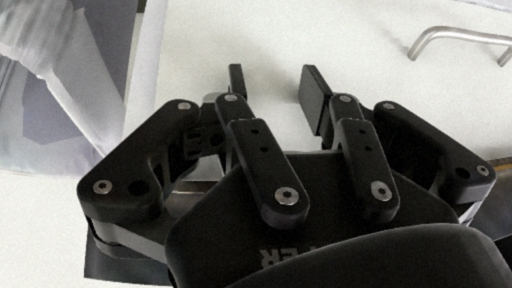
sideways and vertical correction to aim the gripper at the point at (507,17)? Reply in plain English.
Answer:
I'd say 27.1 centimeters to the right and 3.2 centimeters up.
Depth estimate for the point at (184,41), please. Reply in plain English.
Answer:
Its depth is about 19.5 centimeters.
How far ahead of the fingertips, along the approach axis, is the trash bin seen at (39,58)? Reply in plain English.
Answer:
Around 7.5 centimeters to go.
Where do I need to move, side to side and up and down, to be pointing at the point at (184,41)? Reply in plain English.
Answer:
4.8 centimeters to the left and 1.1 centimeters up.
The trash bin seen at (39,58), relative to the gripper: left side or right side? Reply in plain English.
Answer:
Looks like left.
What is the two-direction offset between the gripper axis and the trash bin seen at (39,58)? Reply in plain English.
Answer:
To center the trash bin seen at (39,58) on the tool axis, the gripper moves 17.7 centimeters to the left and 1.3 centimeters down.
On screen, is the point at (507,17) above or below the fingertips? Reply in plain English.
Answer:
In the image, the point at (507,17) is above the fingertips.
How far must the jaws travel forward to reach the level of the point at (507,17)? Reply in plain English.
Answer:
8.9 centimeters in the pointing direction.
